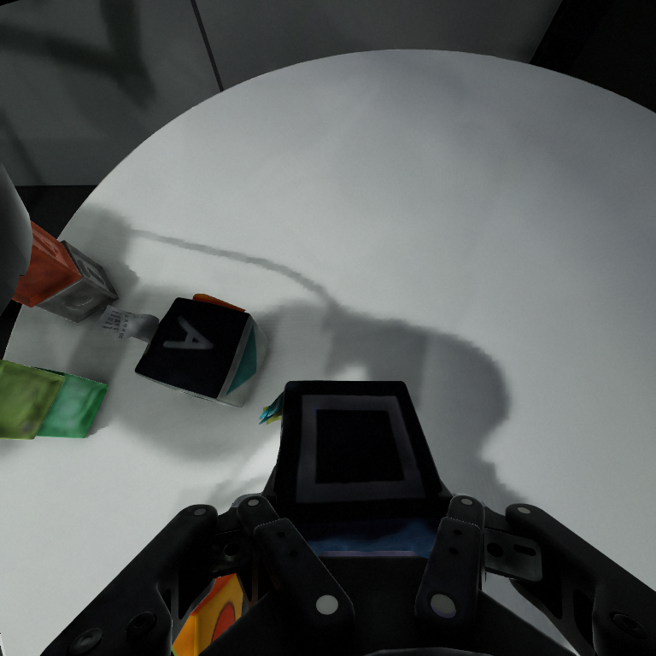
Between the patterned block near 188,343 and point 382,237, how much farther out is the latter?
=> Roughly 127 mm.
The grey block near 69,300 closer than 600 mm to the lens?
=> Yes.
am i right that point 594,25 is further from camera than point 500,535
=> Yes.
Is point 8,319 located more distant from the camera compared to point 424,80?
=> Yes.
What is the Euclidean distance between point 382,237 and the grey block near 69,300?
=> Roughly 359 mm.
